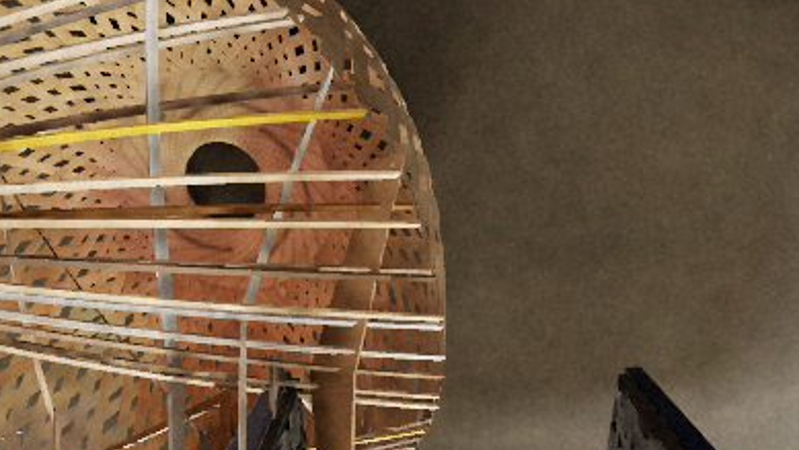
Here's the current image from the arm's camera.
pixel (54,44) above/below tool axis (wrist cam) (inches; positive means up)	3.8
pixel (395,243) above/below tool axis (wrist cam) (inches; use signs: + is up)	0.6
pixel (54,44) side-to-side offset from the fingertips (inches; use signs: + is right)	-5.6
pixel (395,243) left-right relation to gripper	left
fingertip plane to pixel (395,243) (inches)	4.1
